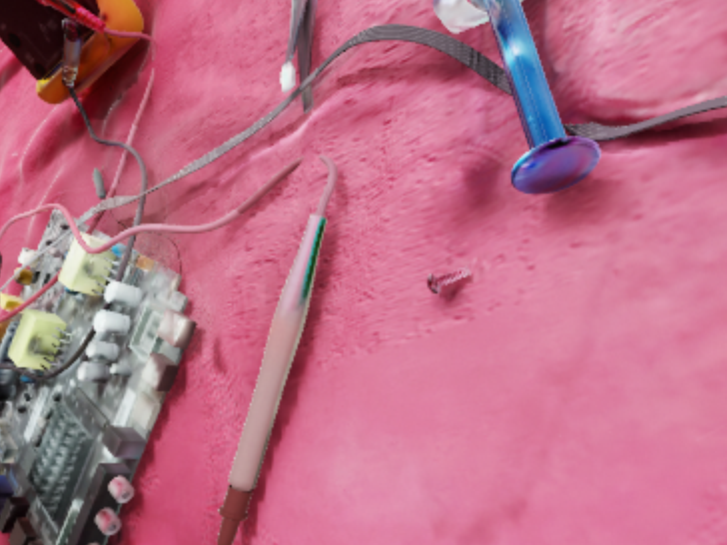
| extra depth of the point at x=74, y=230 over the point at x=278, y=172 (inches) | 2.4 |
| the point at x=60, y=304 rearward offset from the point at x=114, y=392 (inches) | 2.3 |
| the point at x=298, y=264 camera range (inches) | 7.0 |
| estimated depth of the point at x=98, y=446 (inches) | 9.2 |
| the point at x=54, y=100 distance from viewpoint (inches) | 13.7 |
